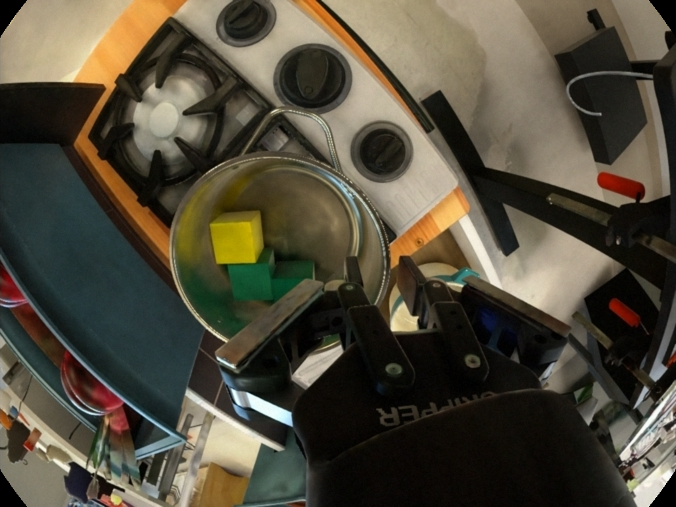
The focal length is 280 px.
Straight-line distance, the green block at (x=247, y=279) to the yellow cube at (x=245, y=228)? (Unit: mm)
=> About 37 mm
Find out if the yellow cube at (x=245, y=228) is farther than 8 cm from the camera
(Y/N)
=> Y
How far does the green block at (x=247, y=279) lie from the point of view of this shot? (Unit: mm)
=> About 184 mm
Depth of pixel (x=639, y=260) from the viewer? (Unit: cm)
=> About 23.6 cm
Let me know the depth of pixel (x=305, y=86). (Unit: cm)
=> About 16.5 cm
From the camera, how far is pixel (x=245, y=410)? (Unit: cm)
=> About 8.1 cm
